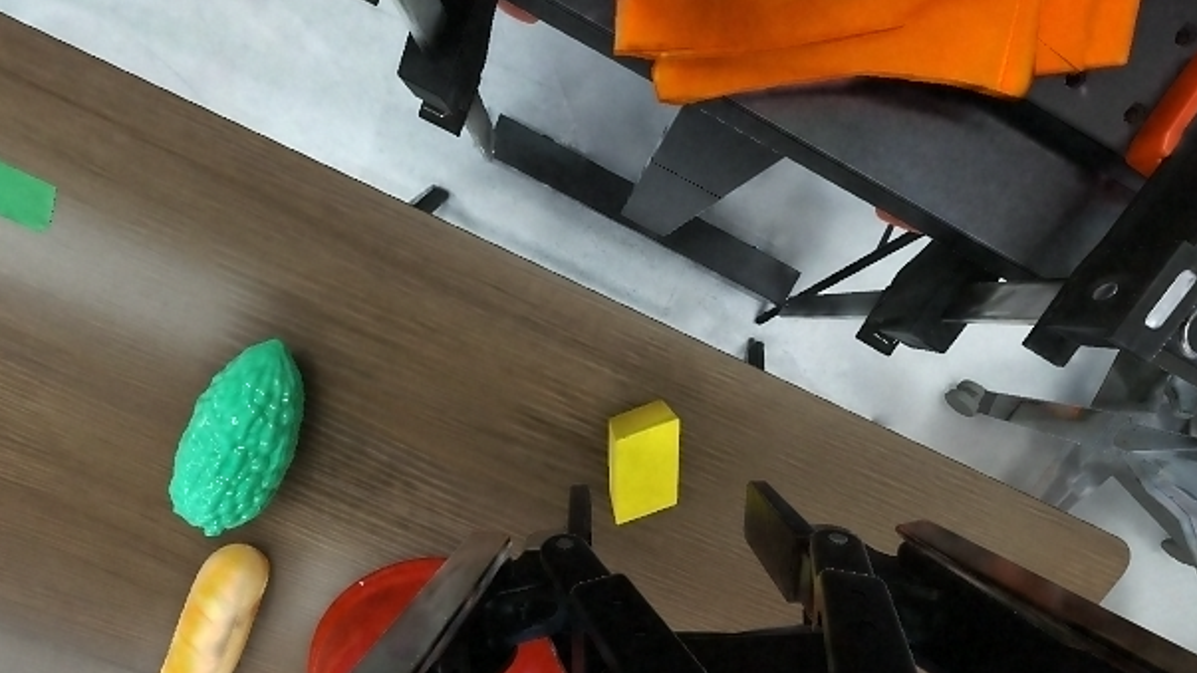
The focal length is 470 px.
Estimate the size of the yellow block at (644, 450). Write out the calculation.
Physical span ≈ 5.3 cm
Edges: (644, 404), (644, 515)
Span in pixels = 515 - 404 = 111 px
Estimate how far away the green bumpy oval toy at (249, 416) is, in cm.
20.6
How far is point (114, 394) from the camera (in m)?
0.229
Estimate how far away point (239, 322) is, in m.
0.221
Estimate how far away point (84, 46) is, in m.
0.766
